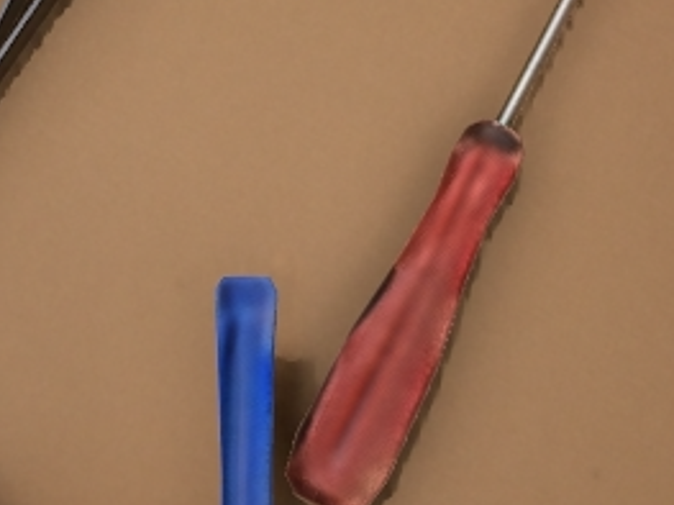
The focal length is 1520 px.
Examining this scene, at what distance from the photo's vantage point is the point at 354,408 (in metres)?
0.25

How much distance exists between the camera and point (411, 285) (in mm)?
256

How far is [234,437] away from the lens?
0.694 feet

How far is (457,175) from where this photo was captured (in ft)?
0.86

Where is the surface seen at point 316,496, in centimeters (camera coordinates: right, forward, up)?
(-0.3, 24.7, -3.9)

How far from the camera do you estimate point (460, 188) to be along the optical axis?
26.2 centimetres

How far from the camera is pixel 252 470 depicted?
8.29 inches

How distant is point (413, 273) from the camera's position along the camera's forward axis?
25.7cm

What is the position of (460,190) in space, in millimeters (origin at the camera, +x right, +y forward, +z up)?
(21, 262, 11)

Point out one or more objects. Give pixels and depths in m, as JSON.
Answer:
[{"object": "red handled screwdriver", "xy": [413, 301], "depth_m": 0.254}]

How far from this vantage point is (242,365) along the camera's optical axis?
214 millimetres
